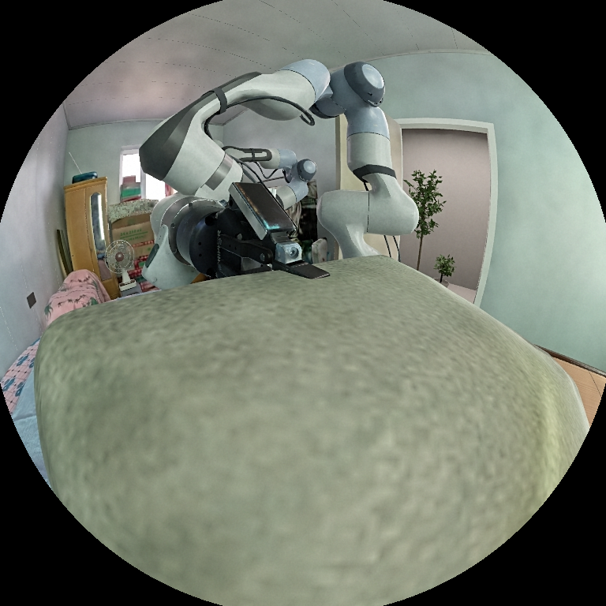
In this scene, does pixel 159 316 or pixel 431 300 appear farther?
pixel 431 300

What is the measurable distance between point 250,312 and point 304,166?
1.035m

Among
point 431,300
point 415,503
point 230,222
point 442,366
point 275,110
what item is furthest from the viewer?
point 275,110

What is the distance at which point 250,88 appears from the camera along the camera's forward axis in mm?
212

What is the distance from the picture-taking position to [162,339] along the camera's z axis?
60 millimetres

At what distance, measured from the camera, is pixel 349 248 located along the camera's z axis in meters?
0.488

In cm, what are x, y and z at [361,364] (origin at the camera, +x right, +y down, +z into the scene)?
(1.9, 1.9, 6.5)

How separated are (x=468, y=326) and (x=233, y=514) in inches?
5.52

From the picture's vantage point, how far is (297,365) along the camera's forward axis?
62 millimetres

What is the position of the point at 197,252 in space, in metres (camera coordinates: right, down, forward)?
(-0.102, -0.049, 0.189)

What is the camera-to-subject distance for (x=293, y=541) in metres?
0.023

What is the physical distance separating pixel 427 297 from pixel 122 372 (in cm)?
16.6

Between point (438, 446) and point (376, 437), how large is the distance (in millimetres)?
20

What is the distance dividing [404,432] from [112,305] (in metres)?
0.119

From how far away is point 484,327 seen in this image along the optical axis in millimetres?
105

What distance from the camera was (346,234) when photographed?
0.474 m

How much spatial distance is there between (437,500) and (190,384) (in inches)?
2.82

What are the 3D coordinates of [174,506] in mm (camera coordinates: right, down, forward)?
(-26, 42, 24)

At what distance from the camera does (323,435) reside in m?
0.043

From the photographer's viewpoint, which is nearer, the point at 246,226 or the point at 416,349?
the point at 416,349

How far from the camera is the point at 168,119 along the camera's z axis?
0.562 feet

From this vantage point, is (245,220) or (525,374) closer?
(525,374)

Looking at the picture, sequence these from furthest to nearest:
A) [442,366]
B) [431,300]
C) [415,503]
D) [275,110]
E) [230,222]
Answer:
1. [275,110]
2. [230,222]
3. [431,300]
4. [442,366]
5. [415,503]
